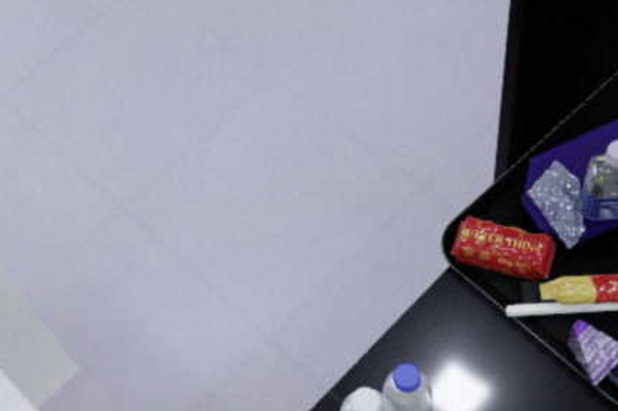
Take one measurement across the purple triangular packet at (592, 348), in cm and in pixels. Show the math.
Real size ≈ 6.6 cm
Edges: (573, 329), (611, 367)
Size in the image = √((611 − 573)² + (367 − 329)²) = 54 px
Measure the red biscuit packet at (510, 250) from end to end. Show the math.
Real size ≈ 12.6 cm
Edges: (456, 238), (552, 260)
Size in the image = √((552 − 456)² + (260 − 238)²) = 98 px
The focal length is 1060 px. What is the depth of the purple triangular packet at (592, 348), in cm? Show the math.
Depth = focal length × real size / size in the image = 1060 × 6.6 / 54 = 129.6 cm
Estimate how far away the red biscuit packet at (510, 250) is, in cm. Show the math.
Depth = focal length × real size / size in the image = 1060 × 12.6 / 98 = 136.3 cm
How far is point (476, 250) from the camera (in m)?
1.394
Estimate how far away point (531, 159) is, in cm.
146.0
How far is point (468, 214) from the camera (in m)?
1.464
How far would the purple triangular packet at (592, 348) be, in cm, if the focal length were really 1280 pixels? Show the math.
Depth = focal length × real size / size in the image = 1280 × 6.6 / 54 = 156.4 cm
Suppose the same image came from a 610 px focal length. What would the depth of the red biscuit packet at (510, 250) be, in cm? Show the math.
Depth = focal length × real size / size in the image = 610 × 12.6 / 98 = 78.4 cm
